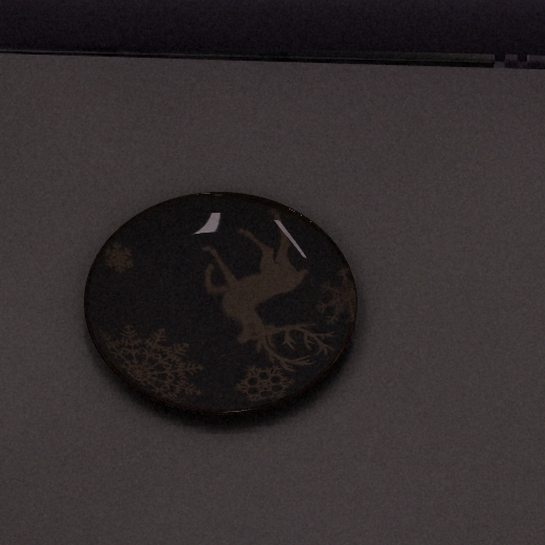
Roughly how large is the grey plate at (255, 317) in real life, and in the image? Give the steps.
Physical size ≈ 21.6 cm
Edge pixels: (84, 303), (357, 303)
Size in the image = 357 - 84 = 273 px
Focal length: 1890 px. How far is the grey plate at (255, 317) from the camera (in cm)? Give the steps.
Distance from the camera = focal length · physical size / size in the image = 1890 · 21.6 / 273 = 149.5 cm
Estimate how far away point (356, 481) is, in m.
1.426
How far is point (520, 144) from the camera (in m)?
1.619
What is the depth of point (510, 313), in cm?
151.7
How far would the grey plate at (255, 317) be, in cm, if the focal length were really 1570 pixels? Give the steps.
Distance from the camera = focal length · physical size / size in the image = 1570 · 21.6 / 273 = 124.2 cm
